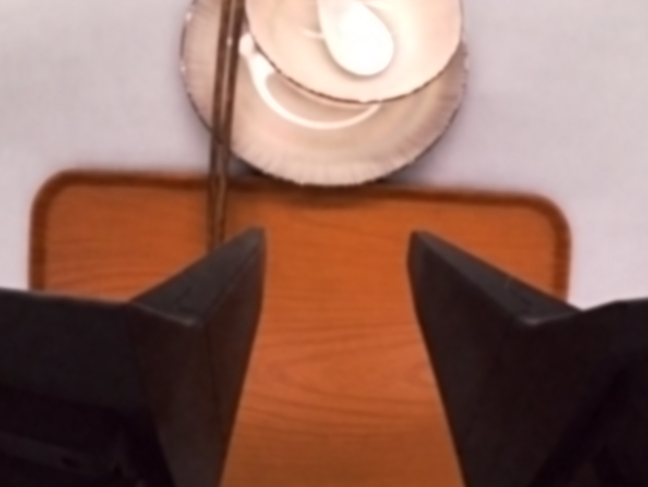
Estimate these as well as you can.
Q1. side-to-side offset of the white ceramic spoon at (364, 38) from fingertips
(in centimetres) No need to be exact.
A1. right 3 cm

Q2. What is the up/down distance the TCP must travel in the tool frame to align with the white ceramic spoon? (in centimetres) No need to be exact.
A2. up 5 cm

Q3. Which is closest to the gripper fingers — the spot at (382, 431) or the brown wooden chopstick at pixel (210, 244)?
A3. the brown wooden chopstick at pixel (210, 244)

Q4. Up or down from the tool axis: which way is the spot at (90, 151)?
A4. down

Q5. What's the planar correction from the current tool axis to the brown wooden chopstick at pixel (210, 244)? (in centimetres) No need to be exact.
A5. left 6 cm, then down 6 cm

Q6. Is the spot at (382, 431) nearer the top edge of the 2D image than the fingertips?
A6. no

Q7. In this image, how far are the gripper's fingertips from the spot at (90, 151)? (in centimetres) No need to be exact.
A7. 23 cm

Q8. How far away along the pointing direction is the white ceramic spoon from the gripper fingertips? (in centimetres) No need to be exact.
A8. 18 cm

